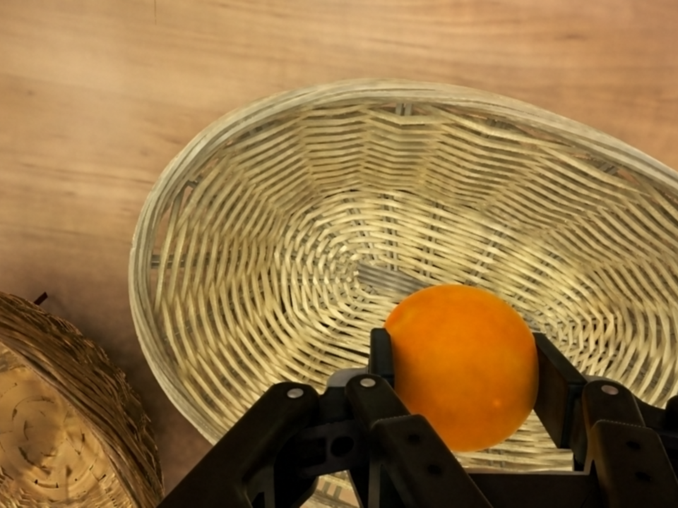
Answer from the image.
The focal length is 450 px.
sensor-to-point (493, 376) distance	132 millimeters
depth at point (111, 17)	183 millimeters
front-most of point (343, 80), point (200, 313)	point (343, 80)
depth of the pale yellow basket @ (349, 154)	162 millimeters
